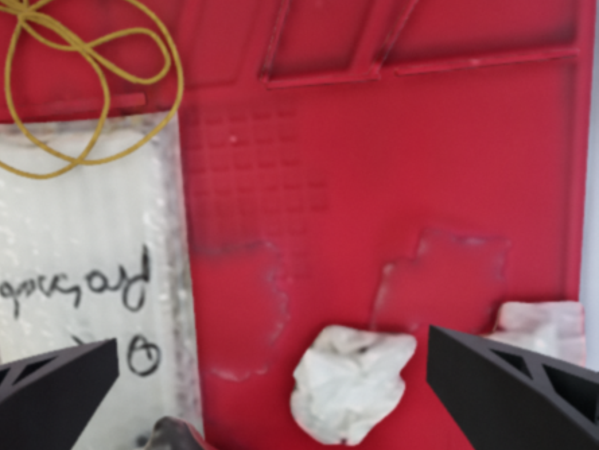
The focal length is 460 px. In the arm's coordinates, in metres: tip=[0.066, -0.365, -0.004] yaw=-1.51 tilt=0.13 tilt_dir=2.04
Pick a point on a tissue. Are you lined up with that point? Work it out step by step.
Tissue: at (368, 363)
Spot straight below the gripper: (286, 269)
Error right in the picture: about 0.030 m
Error up in the picture: about -0.033 m
Picture right, in the arm's axes = (cos(yaw), sin(yaw)) = (cos(-1.51), sin(-1.51)) = (0.061, -0.998)
Picture up, in the arm's axes = (-sin(yaw), cos(yaw)) = (0.998, 0.061)
Move = error right * picture right + error up * picture up = 0.030 * (0.061, -0.998) + (-0.033) * (0.998, 0.061) = (-0.031, -0.032) m
Target = tip + move = (0.066, -0.365) + (-0.031, -0.032) = (0.035, -0.397) m
Length of the move = sqrt((-0.031)^2 + (-0.032)^2) = 0.045 m
Lined up (within 0.02 m)? 0.045 >= 0.02, so no
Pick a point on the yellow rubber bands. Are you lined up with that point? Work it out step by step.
Yellow rubber bands: at (19, 11)
Spot straight below the gripper: (286, 269)
Error right in the picture: about -0.095 m
Error up in the picture: about 0.095 m
Picture right, in the arm's axes = (cos(yaw), sin(yaw)) = (cos(-1.51), sin(-1.51)) = (0.061, -0.998)
Picture up, in the arm's axes = (-sin(yaw), cos(yaw)) = (0.998, 0.061)
Move = error right * picture right + error up * picture up = -0.095 * (0.061, -0.998) + 0.095 * (0.998, 0.061) = (0.089, 0.101) m
Target = tip + move = (0.066, -0.365) + (0.089, 0.101) = (0.155, -0.264) m
Length of the move = sqrt(0.089^2 + 0.101^2) = 0.135 m
Lined up (within 0.02 m)? 0.135 >= 0.02, so no
